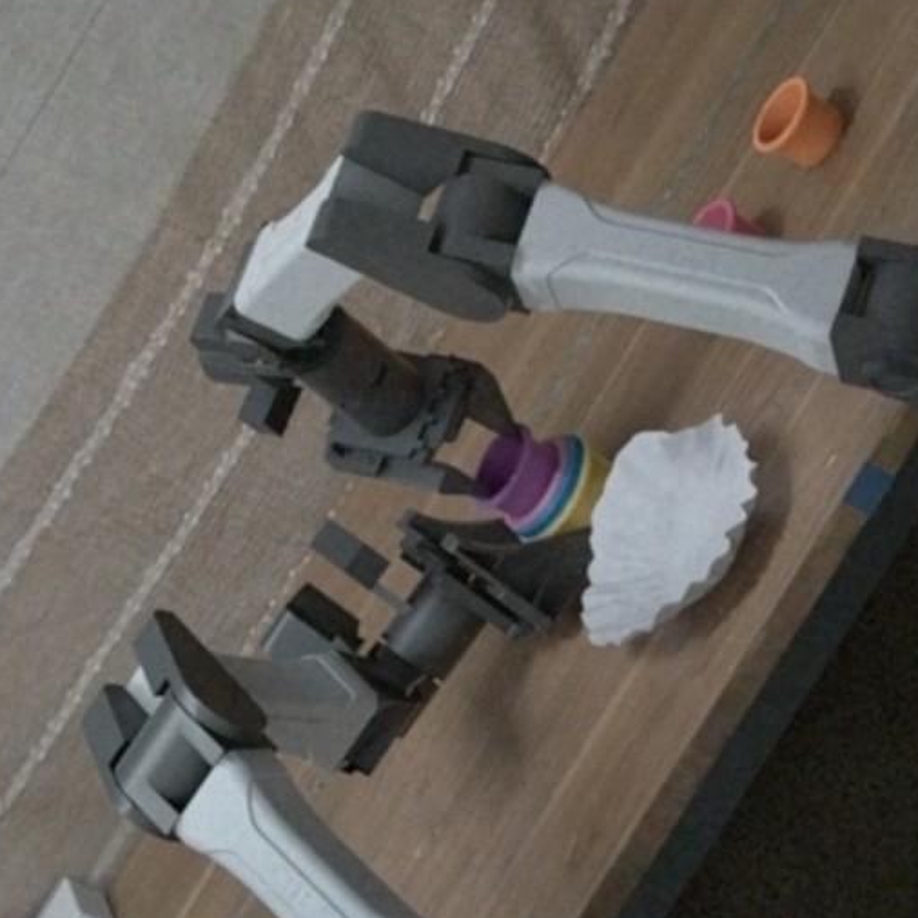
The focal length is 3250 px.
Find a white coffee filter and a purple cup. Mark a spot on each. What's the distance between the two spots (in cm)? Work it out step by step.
White coffee filter: at (693, 537), depth ≈ 218.7 cm
Purple cup: at (517, 488), depth ≈ 227.7 cm
Offset across the image ≈ 12.0 cm
Depth offset = 227.7 - 218.7 = 9.0 cm
Straight-line distance = sqrt(offset across the image^2 + depth offset^2) = sqrt(12.0^2 + 9.0^2) = 15.0 cm
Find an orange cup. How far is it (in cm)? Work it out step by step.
Pixel: (781, 122)
Edge pixels: (772, 152), (823, 100)
Apparent size = sqrt((823 - 772)^2 + (152 - 100)^2) = 73 px
Physical size ≈ 5.2 cm
Depth = focal length * physical size / apparent size = 3250 * 5.2 / 73 = 231.5 cm
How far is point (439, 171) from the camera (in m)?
1.920
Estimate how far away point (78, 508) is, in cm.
272.4
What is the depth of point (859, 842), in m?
3.491
